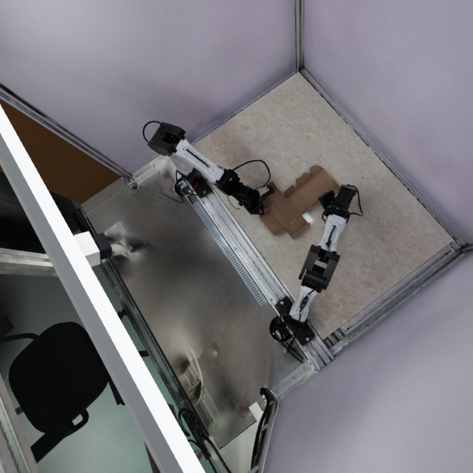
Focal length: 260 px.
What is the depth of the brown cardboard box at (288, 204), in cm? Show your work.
Physical size ~ 37.3 cm
Endpoints: (265, 224), (327, 173)
Apparent size = sqrt((327 - 265)**2 + (224 - 173)**2) = 80 px
Depth = focal length * physical size / apparent size = 260 * 37.3 / 80 = 121.2 cm
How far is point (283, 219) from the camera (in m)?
1.203
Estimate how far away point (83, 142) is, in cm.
101.6
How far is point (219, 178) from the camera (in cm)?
95.6
